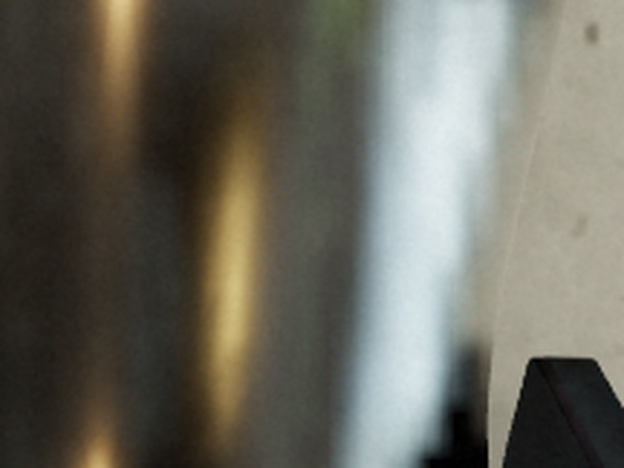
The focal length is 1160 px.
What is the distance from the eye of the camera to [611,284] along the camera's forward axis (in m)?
0.20

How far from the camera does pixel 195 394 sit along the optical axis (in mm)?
103

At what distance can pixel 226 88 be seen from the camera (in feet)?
0.32

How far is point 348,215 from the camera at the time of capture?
0.10 metres

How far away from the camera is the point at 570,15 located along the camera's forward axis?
19.3cm

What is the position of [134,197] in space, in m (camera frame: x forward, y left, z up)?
(0.099, 0.015, 0.003)

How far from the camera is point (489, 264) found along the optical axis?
0.391 ft

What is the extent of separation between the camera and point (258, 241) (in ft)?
0.33

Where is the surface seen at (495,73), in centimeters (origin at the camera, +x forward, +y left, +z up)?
(11.0, -1.6, 1.5)

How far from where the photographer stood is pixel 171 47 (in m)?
0.10

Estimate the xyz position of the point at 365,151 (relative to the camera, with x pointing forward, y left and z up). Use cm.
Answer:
(10.2, -0.4, 0.7)

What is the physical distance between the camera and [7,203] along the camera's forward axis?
0.10 meters
